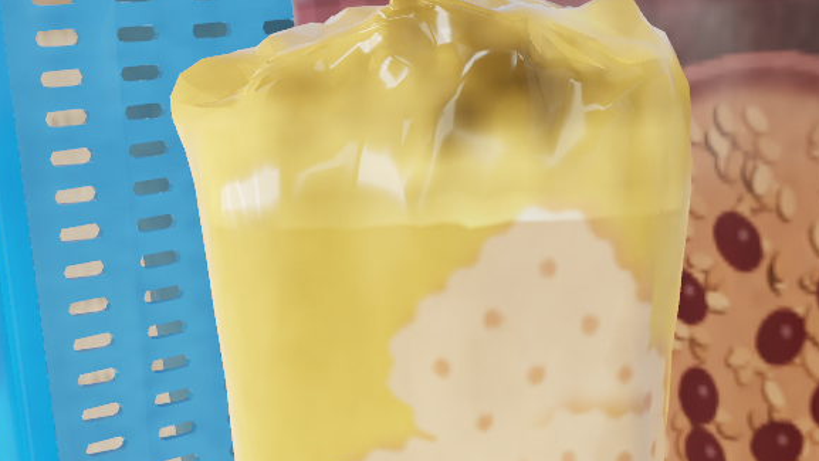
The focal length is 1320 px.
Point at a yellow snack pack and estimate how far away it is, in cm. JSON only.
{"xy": [500, 419], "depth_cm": 11.5}
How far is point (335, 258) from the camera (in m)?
0.110
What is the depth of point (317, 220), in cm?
10.9
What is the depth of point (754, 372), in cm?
20.5
